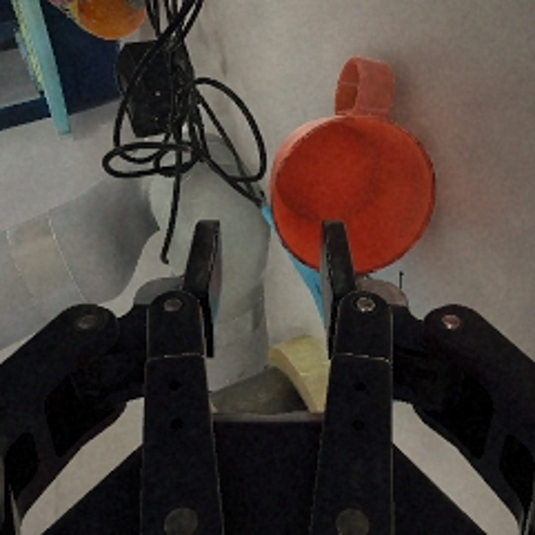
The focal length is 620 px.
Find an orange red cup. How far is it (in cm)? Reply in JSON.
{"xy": [374, 174], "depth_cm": 25.7}
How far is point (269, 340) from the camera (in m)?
0.521
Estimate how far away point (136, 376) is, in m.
0.143
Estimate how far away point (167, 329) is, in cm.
13.6
